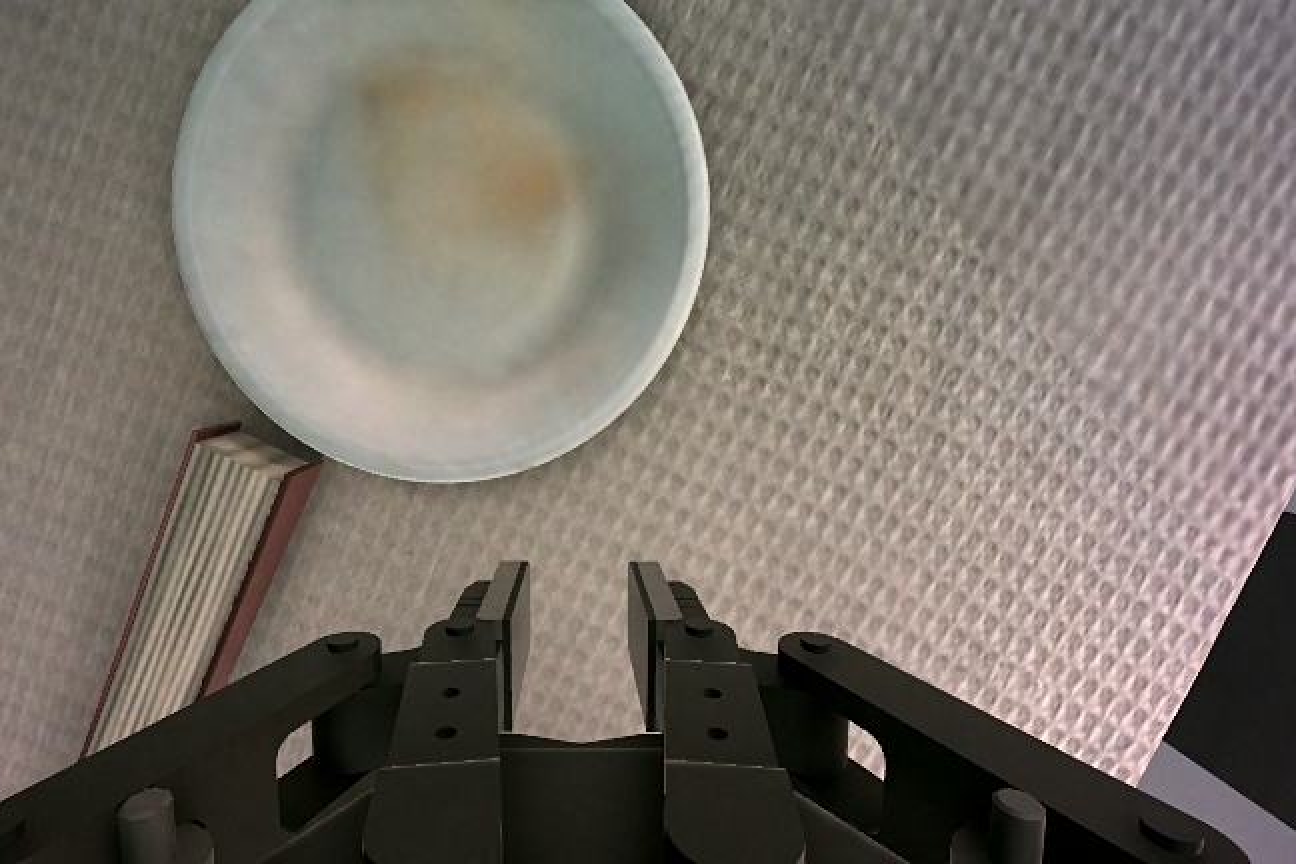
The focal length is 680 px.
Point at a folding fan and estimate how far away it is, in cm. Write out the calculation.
Position in the image: (243, 475)
Edge pixels: (140, 582), (249, 630)
Size in pixels = √((249 - 140)² + (630 - 582)²) = 119 px
Real size ≈ 4.0 cm
Distance from the camera = focal length × real size / size in pixels = 680 × 4.0 / 119 = 22.9 cm
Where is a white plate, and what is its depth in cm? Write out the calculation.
Position in the image: (319, 227)
Edge pixels: (174, 241), (707, 241)
Size in pixels = 707 - 174 = 533 px
Real size ≈ 17.1 cm
Distance from the camera = focal length × real size / size in pixels = 680 × 17.1 / 533 = 21.8 cm
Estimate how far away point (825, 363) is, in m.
0.240
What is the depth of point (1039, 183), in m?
0.232
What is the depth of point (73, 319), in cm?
24.0
